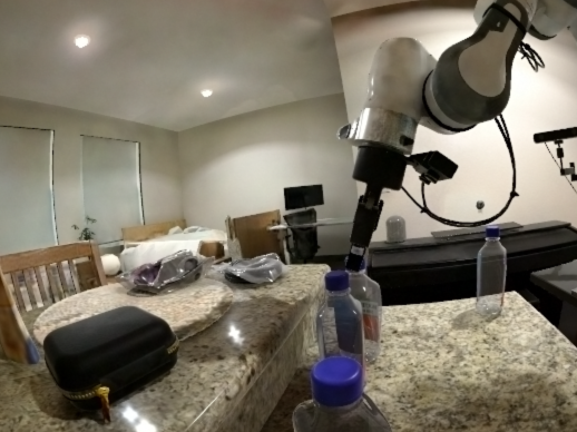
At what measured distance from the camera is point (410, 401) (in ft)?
0.896

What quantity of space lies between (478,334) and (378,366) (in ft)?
0.653

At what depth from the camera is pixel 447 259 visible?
47.10 inches

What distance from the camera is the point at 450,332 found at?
410 mm

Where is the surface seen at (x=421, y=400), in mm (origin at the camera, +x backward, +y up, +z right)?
(-268, -245, 169)

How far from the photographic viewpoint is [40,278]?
59.2cm

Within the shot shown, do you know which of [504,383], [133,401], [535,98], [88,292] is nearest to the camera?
[133,401]

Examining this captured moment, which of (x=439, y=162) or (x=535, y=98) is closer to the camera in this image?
(x=439, y=162)

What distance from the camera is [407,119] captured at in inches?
12.62

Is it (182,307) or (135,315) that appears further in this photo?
(182,307)

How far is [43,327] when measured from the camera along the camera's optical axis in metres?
0.281

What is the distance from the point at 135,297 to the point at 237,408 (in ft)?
1.085

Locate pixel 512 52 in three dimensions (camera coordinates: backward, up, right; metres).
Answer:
(-0.209, 0.200, 0.278)

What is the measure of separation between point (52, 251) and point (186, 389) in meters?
0.813

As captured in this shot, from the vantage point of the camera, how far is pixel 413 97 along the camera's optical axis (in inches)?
12.54

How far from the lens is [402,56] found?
305mm

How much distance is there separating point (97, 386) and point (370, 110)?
43.1 centimetres
